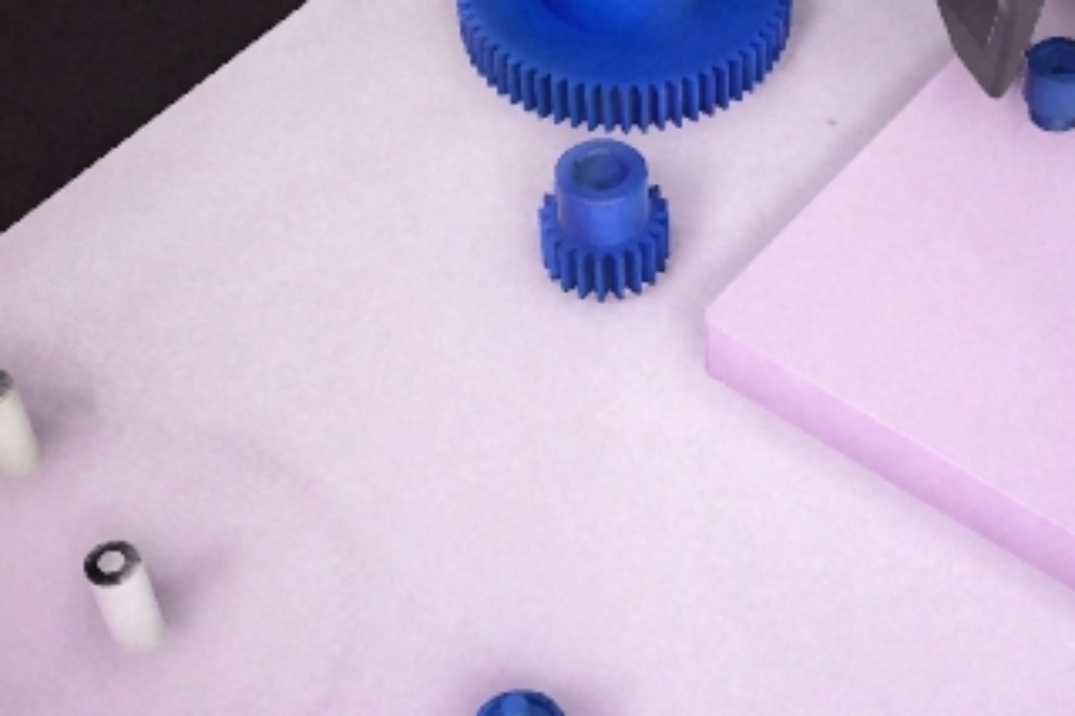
Compared to 0.01 m, is the small blue gear at (596,223) wider?
[A] No
[B] Yes
Answer:
B
Please tell me the depth of the small blue gear at (596,223) as seen from the camera.
[A] 0.212 m
[B] 0.575 m
[C] 0.948 m
[D] 0.349 m
Answer:
D
